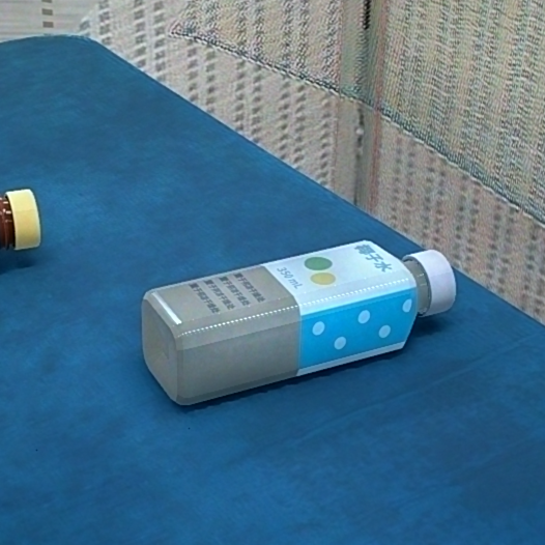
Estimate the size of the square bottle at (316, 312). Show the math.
Actual span ≈ 18.3 cm
Edges: (144, 353), (428, 287)
Apparent span = sqrt((428 - 144)^2 + (353 - 287)^2) = 292 px
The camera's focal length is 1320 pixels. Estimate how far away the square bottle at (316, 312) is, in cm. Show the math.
Depth = focal length * actual span / apparent span = 1320 * 18.3 / 292 = 82.7 cm
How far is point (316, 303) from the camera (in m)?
0.780
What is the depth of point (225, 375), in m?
0.772
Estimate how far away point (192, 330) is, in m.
0.751
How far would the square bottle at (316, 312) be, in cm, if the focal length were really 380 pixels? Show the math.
Depth = focal length * actual span / apparent span = 380 * 18.3 / 292 = 23.8 cm
